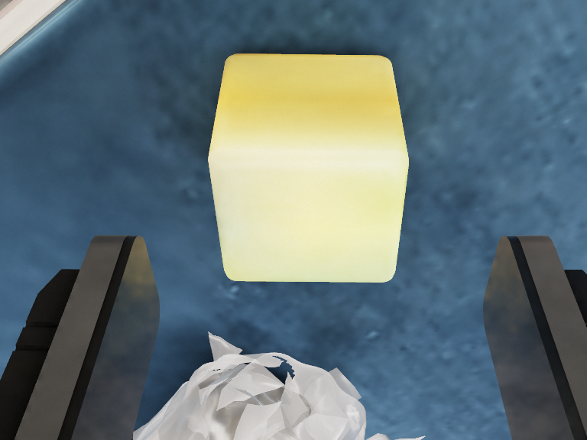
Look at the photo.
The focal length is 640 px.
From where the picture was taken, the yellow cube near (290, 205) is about 11.9 centimetres away.
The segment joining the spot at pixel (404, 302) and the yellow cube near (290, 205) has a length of 8.6 centimetres.
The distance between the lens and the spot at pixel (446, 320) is 19.9 centimetres.
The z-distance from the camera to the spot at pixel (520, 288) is 9.3 centimetres.
